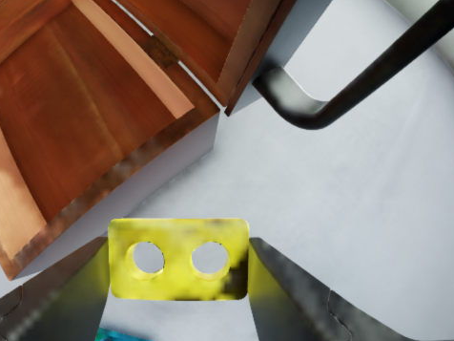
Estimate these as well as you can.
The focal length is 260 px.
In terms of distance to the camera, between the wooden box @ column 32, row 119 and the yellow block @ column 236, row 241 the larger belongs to the wooden box.
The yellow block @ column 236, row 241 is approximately 26 mm in width.
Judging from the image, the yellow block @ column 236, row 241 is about 44 mm long.
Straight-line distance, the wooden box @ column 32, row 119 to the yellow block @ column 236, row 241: 190 mm.
